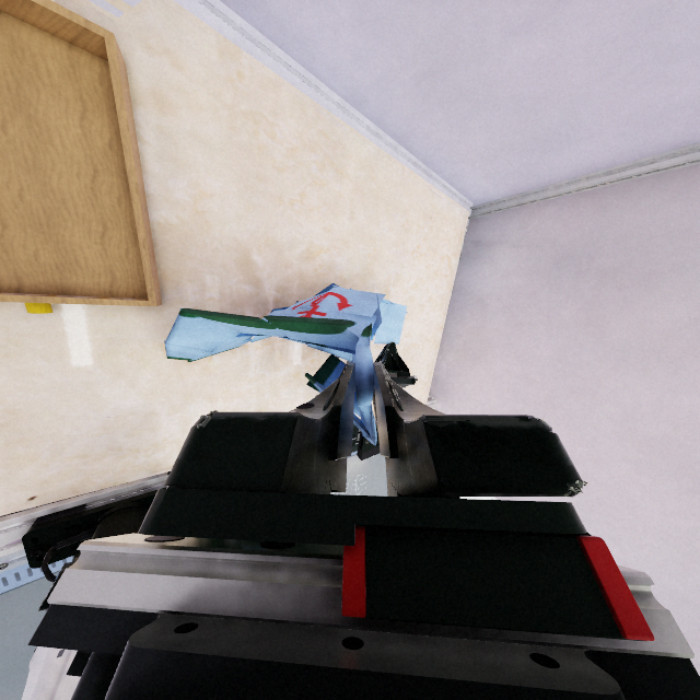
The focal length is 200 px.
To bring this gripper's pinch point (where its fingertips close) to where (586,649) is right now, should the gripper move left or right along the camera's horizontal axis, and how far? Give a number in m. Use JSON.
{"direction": "right", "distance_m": 0.018}

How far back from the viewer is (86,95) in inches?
9.52

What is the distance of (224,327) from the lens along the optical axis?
251mm

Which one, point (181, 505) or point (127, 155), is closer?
point (181, 505)

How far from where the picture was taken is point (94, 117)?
9.78 inches

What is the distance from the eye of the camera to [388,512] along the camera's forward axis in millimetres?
26

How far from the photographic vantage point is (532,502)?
0.084 ft

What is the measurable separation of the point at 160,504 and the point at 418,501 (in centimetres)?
3.6

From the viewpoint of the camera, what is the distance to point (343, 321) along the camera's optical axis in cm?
15.3

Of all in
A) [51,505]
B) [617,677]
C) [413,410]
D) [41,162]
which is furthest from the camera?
[51,505]

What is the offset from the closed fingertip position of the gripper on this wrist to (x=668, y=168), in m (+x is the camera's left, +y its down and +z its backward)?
(-0.655, -0.383, -0.281)

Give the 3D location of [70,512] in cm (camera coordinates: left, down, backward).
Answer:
(44.3, 25.7, -32.3)

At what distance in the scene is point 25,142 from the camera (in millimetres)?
229

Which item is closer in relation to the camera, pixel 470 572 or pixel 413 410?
pixel 470 572

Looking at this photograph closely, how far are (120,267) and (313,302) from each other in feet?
0.912

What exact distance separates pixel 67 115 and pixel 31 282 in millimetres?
203

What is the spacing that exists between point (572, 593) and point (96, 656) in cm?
5.9

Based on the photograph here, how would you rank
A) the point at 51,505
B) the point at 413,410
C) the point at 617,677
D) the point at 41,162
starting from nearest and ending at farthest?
the point at 617,677 < the point at 413,410 < the point at 41,162 < the point at 51,505

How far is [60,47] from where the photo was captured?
0.741 ft

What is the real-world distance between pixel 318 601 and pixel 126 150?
441 mm

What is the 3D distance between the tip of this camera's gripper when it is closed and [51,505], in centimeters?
55.3

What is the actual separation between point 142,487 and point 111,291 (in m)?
0.350

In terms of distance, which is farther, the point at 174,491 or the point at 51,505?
the point at 51,505

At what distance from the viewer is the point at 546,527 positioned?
0.079ft

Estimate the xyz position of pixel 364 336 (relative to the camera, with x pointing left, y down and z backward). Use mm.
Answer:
(-12, -11, -159)

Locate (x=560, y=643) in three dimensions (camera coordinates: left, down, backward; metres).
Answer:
(-0.024, 0.033, -0.023)

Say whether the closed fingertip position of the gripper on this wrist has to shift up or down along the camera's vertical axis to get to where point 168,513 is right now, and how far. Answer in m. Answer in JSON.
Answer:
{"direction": "down", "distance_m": 0.017}
